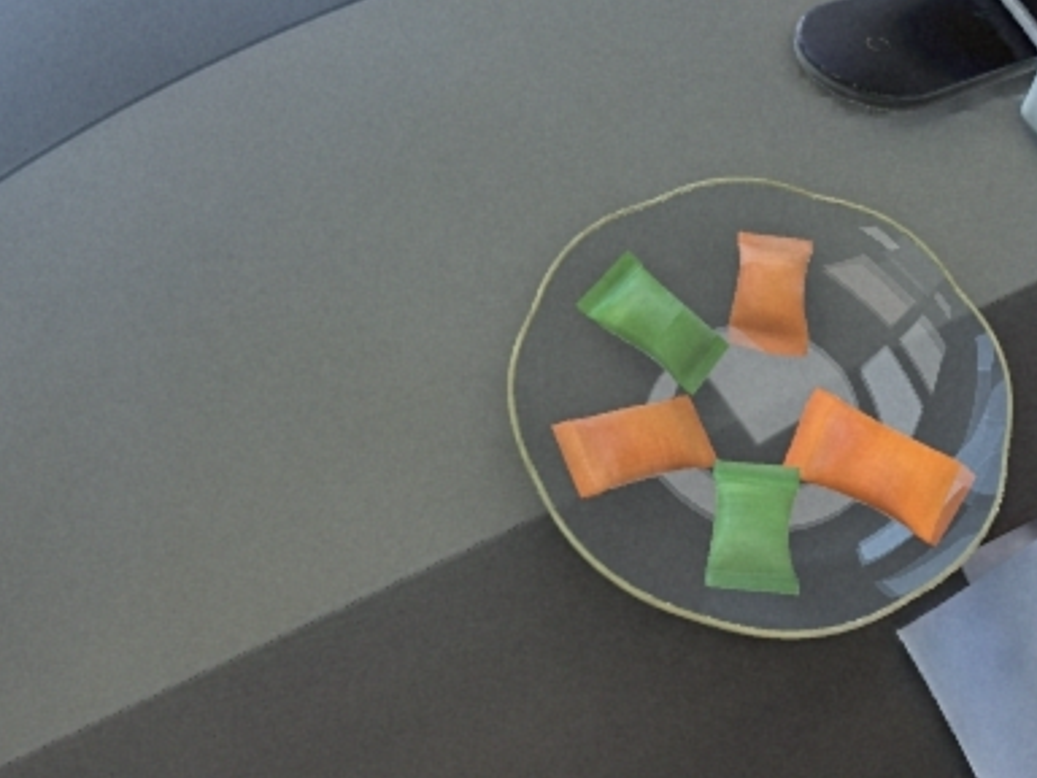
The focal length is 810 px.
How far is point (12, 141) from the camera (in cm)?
33.8
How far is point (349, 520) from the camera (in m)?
0.251
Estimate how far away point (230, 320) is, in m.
0.282
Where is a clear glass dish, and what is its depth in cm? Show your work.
Position in the image: (652, 541)
Opposite edges: (516, 338), (1004, 478)
Span in pixels = √((1004 − 516)² + (478 − 338)²) = 508 px
Real span ≈ 15.5 cm
Distance from the camera = focal length × real span / span in pixels = 810 × 15.5 / 508 = 24.7 cm
